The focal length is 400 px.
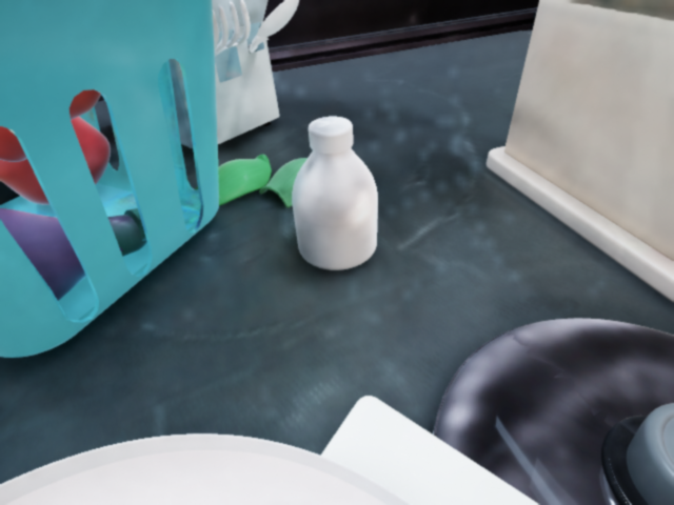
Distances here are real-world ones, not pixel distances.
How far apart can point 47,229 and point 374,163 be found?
0.570 feet

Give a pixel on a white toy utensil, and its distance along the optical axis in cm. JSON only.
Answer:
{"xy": [291, 6], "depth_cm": 22.0}

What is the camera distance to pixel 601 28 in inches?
6.32

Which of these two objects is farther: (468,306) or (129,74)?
(468,306)

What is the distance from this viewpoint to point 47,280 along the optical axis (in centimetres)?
14.8

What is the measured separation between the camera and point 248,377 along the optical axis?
13.9 cm

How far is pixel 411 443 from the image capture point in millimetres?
100

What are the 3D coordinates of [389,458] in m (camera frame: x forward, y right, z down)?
(0.099, 0.013, 0.051)

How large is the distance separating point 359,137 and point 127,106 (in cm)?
17.8

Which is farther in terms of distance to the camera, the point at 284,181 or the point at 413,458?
the point at 284,181

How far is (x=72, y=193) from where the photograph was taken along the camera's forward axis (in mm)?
124

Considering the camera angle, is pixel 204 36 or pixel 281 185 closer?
pixel 204 36

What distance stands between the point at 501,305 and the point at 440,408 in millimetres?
58

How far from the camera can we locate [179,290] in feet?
0.57

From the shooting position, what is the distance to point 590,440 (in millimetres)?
104

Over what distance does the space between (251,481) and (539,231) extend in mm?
173

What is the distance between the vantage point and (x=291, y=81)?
389 mm

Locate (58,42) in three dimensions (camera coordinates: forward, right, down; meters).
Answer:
(0.104, -0.072, -0.055)
